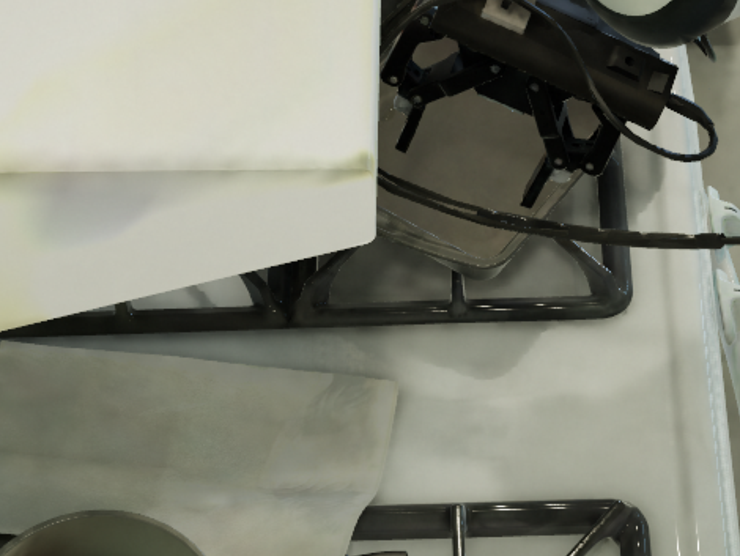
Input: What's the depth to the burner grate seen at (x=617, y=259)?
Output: The burner grate seen at (x=617, y=259) sits about 1.44 meters away.
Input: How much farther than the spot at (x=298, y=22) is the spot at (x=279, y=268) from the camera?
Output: About 0.76 meters further away.
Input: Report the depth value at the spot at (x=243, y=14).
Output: Roughly 0.69 meters.
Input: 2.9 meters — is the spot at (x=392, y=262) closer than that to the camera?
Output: Yes.
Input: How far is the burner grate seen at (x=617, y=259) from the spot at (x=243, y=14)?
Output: I get 0.78 meters.
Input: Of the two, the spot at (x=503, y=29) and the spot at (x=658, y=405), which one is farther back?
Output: That would be the spot at (x=658, y=405).
